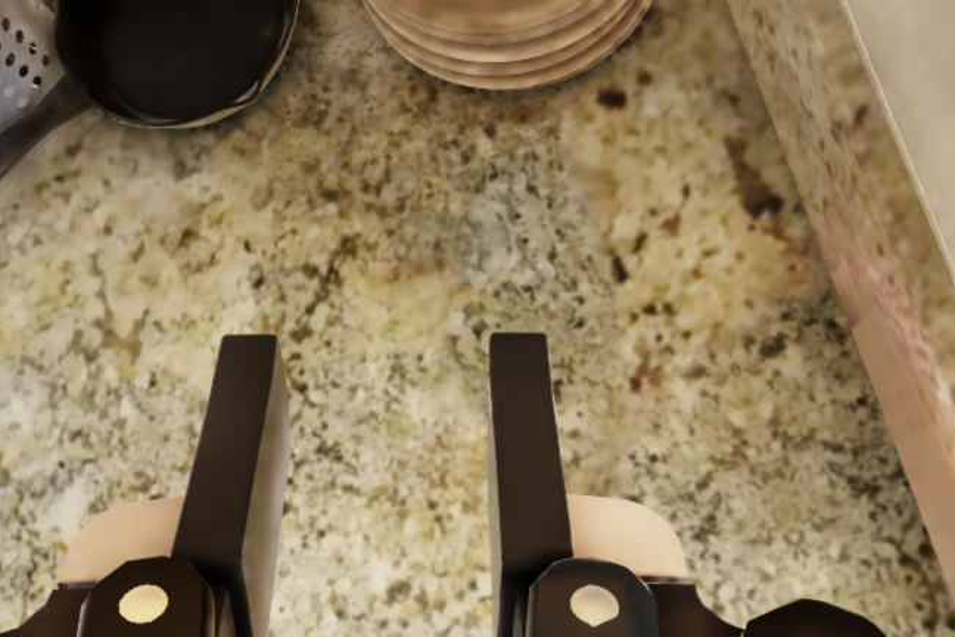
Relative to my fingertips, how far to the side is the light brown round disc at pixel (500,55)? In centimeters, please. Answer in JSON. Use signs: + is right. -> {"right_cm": 4.8}
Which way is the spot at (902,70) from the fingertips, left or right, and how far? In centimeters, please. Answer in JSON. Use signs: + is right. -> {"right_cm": 22.0}
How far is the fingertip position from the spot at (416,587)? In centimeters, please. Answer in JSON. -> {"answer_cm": 43.7}
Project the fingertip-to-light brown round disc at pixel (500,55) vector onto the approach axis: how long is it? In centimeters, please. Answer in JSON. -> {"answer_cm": 42.8}
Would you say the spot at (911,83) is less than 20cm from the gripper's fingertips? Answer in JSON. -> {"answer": false}
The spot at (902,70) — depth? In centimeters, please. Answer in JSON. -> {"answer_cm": 44.6}
